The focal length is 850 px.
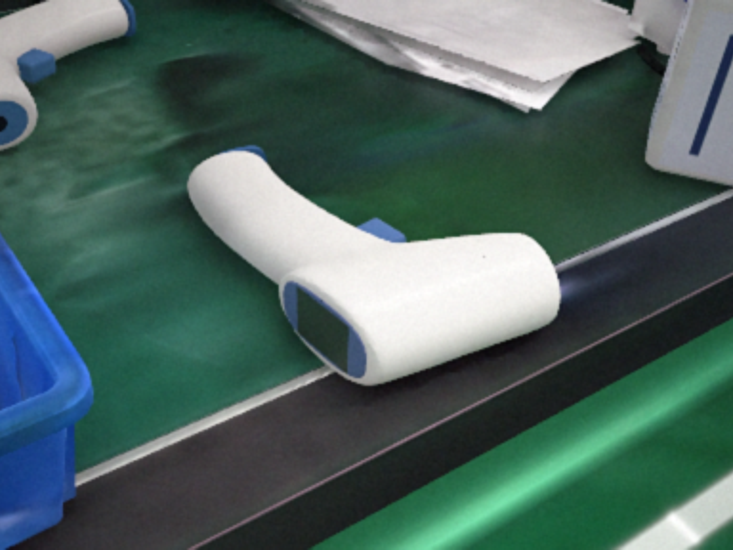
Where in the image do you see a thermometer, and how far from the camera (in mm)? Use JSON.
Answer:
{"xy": [350, 275], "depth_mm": 283}

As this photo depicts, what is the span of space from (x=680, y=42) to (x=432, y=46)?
0.151 meters

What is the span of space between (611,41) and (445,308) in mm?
278

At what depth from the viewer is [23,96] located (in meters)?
0.379

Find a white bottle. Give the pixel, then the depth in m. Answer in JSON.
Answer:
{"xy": [714, 134], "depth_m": 0.387}

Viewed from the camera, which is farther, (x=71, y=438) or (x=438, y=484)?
(x=438, y=484)

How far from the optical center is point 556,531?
0.288 meters

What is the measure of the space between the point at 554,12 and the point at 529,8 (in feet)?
0.053

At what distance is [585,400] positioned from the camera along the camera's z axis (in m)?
0.336

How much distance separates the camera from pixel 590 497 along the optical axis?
30.0 cm

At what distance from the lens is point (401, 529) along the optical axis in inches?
11.23

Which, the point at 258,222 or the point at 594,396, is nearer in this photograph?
the point at 258,222

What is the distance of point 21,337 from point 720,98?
11.99 inches

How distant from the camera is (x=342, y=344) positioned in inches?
10.99

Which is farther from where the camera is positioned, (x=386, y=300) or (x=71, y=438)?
(x=386, y=300)

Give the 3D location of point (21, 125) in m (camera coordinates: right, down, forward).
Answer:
(-0.157, -0.068, 0.384)

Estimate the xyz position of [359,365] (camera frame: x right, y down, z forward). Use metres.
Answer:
(-0.002, 0.029, 0.276)

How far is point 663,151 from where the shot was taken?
1.310 feet

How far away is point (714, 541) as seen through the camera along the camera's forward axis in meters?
0.289
